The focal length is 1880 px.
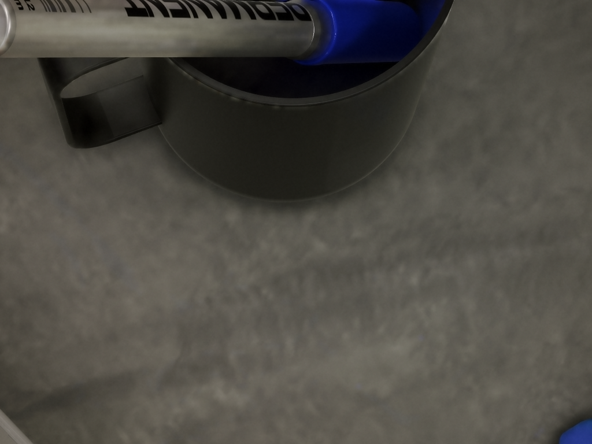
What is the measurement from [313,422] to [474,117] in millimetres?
103

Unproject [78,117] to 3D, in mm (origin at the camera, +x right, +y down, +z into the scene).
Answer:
(-59, -29, 516)

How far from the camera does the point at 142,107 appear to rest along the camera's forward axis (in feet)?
1.705

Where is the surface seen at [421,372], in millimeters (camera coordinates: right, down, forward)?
(36, 43, 533)

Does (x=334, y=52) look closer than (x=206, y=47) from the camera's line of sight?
No

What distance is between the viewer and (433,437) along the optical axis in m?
0.527

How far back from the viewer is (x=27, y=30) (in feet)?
1.264

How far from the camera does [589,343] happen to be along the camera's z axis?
0.535 meters

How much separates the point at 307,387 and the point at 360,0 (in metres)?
0.111

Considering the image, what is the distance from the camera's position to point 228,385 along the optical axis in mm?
529

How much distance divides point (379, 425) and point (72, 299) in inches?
3.68

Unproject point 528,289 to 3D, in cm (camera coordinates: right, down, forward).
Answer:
(6.6, 1.9, 53.8)

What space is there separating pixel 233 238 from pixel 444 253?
0.199ft

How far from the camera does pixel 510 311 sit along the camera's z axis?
536 millimetres

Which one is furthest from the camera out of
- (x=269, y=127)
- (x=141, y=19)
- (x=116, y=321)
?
(x=116, y=321)

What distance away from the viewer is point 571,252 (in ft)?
1.766

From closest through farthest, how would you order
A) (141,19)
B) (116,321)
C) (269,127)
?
(141,19), (269,127), (116,321)

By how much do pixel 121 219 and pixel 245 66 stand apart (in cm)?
6.0

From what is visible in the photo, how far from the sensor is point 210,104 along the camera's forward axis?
455 millimetres

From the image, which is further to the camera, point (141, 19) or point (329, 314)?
point (329, 314)

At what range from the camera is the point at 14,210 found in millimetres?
541

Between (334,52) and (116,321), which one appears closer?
(334,52)

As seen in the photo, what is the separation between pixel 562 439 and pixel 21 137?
0.177 metres
